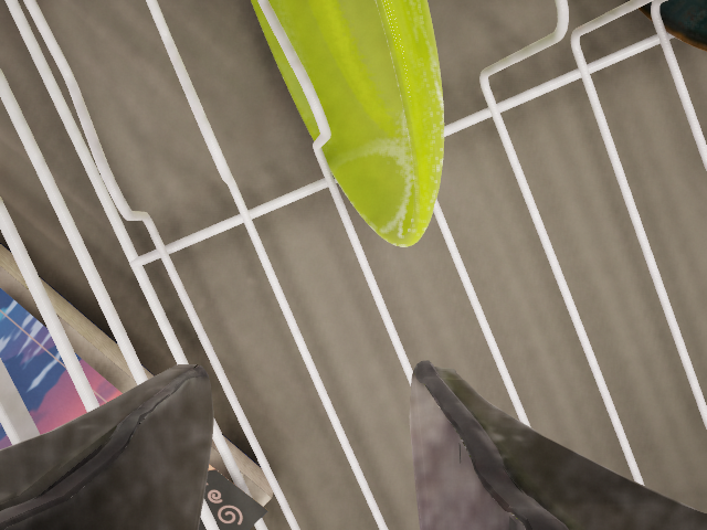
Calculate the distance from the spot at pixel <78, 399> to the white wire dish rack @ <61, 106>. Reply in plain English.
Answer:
Straight-line distance, the spot at pixel <78, 399> to the white wire dish rack @ <61, 106>: 9.9 cm.
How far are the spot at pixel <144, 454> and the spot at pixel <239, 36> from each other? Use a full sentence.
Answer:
Taking depth into account, the spot at pixel <144, 454> and the spot at pixel <239, 36> are 22.7 cm apart.
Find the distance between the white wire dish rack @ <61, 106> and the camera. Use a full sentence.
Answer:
The camera sees the white wire dish rack @ <61, 106> at a depth of 26.9 cm.
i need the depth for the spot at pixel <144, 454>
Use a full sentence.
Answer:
The estimated depth of the spot at pixel <144, 454> from the camera is 8.9 cm.
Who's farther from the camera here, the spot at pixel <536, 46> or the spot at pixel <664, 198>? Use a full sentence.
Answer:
Between the spot at pixel <536, 46> and the spot at pixel <664, 198>, the one lying at greater depth is the spot at pixel <664, 198>.
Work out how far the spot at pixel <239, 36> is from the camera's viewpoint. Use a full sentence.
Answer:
The spot at pixel <239, 36> lies at roughly 29.2 cm from the camera.
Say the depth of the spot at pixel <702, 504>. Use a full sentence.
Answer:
From the look of it, the spot at pixel <702, 504> is 32.0 cm from the camera.
